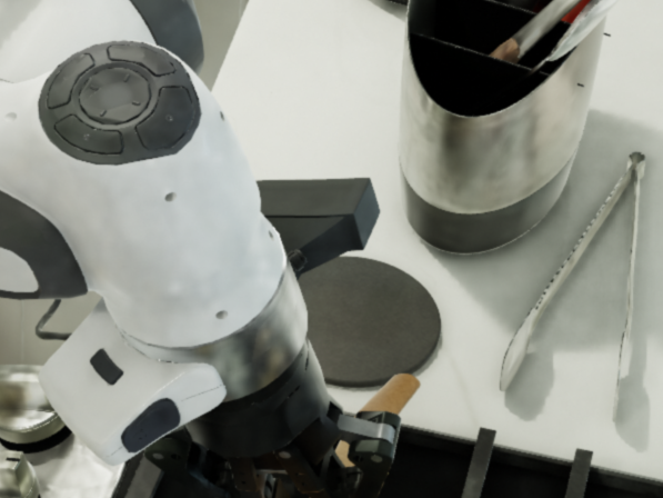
Prompt: Taking depth into account, what's the distance between the steel slotted spoon located at 523,40 and the spot at pixel 570,459?
Response: 29 cm

Prompt: Depth estimate for the spot at pixel 570,459, please.
Response: 158 cm

Prompt: How far is the steel slotted spoon located at 523,40 from me, looking through this camera?
Response: 170 cm

Prompt: Does the spot at pixel 455,484 appear deeper in the image than the spot at pixel 361,106? Write 1 for yes and 0 for no.
Response: 0

Prompt: Answer this for the image: the spot at pixel 184,361 closer to the camera than the spot at pixel 570,460? Write 1 for yes and 0 for no.
Response: 1

Prompt: I want to know how far the spot at pixel 193,240 is from the camera.
Response: 117 cm

Prompt: What's the z-distance of the spot at pixel 132,182 from the camera?
Response: 114 cm

